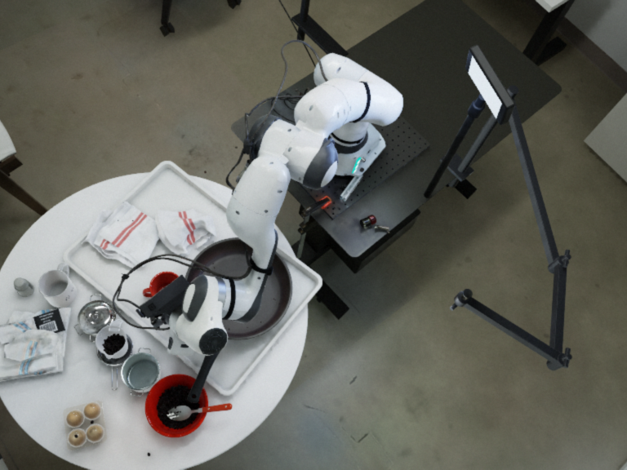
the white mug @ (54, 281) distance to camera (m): 1.77
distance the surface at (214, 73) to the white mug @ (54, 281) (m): 1.62
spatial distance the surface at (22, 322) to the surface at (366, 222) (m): 1.01
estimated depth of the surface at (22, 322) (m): 1.68
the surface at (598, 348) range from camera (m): 2.67
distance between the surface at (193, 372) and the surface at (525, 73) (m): 1.53
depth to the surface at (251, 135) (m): 1.39
